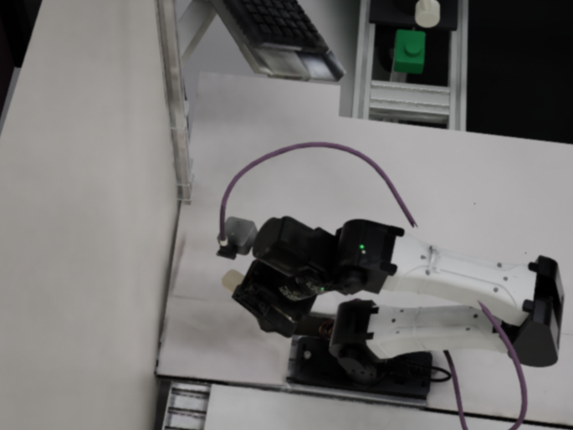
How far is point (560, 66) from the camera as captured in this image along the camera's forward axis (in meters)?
2.367

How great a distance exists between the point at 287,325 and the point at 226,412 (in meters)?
0.203

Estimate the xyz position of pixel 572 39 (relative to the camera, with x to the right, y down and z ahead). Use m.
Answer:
(0.600, -0.368, 2.404)

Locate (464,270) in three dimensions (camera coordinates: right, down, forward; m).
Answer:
(0.216, 0.067, 1.387)

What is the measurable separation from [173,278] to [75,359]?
0.606 meters

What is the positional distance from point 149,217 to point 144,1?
32.5 cm

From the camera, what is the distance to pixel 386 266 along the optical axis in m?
1.373

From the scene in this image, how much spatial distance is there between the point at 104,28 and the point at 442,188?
2.761 ft

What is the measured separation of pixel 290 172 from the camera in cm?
187.4

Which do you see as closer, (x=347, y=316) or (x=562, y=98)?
(x=347, y=316)

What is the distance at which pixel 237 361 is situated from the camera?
5.578 feet

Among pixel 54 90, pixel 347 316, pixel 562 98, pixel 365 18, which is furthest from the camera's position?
pixel 562 98

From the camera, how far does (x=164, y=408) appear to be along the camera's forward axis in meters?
1.746

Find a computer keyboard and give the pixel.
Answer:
[278,26]

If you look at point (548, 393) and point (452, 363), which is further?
point (548, 393)

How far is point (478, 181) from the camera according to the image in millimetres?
1874

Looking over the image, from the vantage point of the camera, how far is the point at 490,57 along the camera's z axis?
237.5 cm

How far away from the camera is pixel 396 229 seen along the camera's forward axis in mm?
1401
